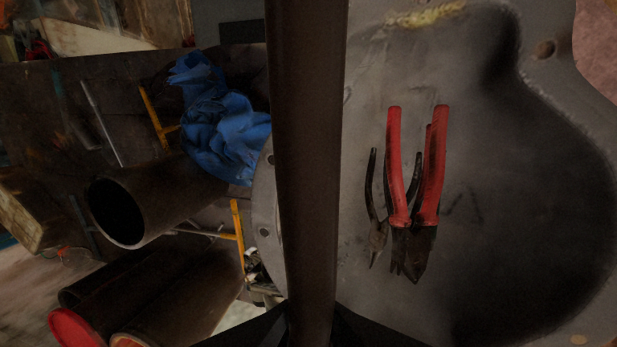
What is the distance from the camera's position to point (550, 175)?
5.99 inches

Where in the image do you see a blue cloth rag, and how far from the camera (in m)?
[230, 157], 0.263 m

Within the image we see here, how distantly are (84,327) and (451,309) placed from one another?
0.459 m

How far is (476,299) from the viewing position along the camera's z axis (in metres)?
0.207

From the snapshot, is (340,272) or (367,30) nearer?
(367,30)

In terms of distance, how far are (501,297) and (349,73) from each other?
0.240m

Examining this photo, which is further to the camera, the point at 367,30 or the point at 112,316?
the point at 112,316

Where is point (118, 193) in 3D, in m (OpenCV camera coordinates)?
(-0.248, 0.026, 0.275)

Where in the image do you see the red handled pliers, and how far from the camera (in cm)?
[414, 263], 22.5 cm

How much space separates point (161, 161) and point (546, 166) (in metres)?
0.386

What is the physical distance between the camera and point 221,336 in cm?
6.1

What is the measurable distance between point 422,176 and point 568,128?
96 mm

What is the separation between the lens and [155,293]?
1.189 feet

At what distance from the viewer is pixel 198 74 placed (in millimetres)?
274

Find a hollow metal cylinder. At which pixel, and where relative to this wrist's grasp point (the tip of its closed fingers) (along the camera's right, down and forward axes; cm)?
(176,183), offset (-16.6, -6.5, 14.3)

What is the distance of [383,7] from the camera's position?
128mm

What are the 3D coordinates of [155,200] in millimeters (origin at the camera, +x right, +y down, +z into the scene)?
(-171, 30, 234)

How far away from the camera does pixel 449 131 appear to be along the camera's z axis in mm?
195

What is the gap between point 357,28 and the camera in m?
0.135

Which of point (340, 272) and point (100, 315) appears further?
point (100, 315)
